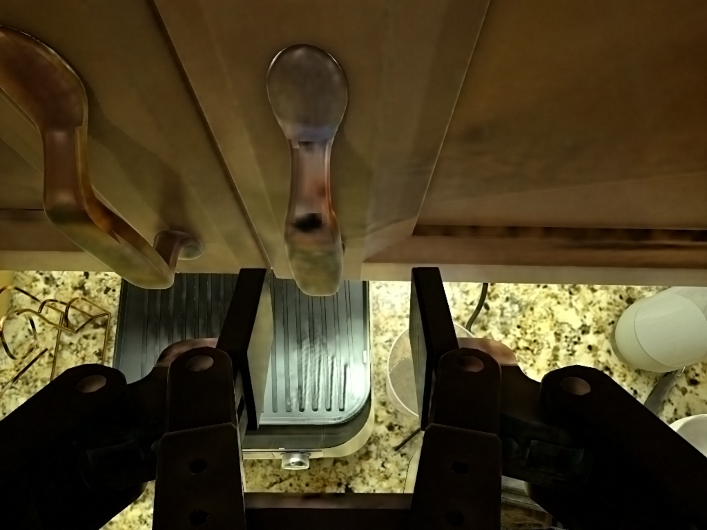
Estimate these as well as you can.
Right now, the surface at (412,179) is 3.9 centimetres from the gripper tips.
Right now, the surface at (133,272) is 5.9 centimetres from the gripper tips.
Right now, the surface at (494,269) is 9.9 centimetres from the gripper tips.
